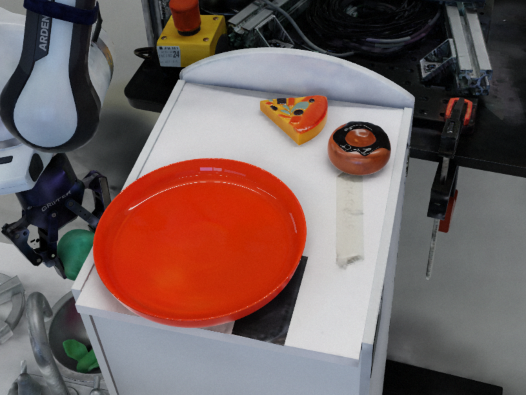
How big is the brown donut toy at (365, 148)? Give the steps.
Real span ≈ 6.0 cm
Opposite edges: (327, 148), (390, 148)
Apparent span = 390 - 327 = 63 px
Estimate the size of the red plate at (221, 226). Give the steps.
Real span ≈ 18.4 cm
Opposite edges: (92, 242), (305, 242)
Apparent span = 305 - 92 = 213 px
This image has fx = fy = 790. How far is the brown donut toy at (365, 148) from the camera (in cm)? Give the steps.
Distance = focal length · real span / apparent span = 790 · 6.0 / 63 = 75.2 cm
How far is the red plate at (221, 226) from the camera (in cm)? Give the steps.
Distance = focal length · real span / apparent span = 790 · 18.4 / 213 = 68.2 cm
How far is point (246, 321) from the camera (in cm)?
63.1
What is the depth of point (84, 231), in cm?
101.9
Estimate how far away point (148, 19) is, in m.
1.12
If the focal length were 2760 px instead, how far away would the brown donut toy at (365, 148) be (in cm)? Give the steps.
Distance = focal length · real span / apparent span = 2760 · 6.0 / 63 = 262.9 cm
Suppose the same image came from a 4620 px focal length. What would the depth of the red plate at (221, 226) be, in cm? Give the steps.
Distance = focal length · real span / apparent span = 4620 · 18.4 / 213 = 399.1 cm
